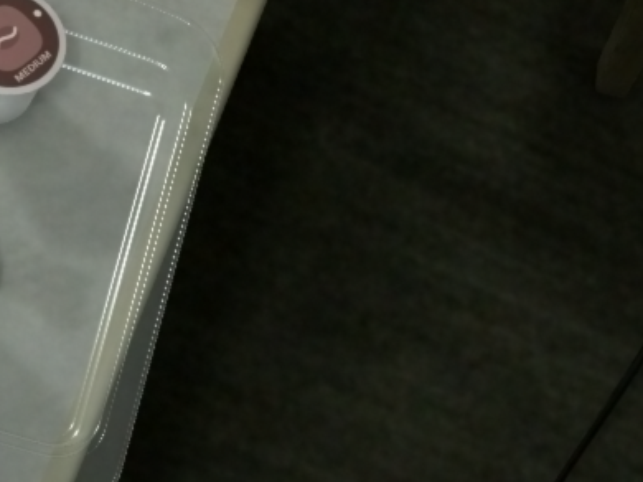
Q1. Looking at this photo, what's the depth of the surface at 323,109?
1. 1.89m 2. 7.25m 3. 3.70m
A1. 1

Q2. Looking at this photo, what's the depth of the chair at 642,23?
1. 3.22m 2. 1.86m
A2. 2

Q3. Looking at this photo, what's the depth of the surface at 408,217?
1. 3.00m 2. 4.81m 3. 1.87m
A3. 3

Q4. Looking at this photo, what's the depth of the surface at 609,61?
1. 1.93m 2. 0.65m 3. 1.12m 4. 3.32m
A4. 1

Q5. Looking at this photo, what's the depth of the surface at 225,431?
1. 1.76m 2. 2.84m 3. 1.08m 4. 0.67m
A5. 1

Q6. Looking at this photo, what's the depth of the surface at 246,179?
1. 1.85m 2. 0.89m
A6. 1

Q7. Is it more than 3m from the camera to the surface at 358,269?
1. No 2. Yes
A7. 1

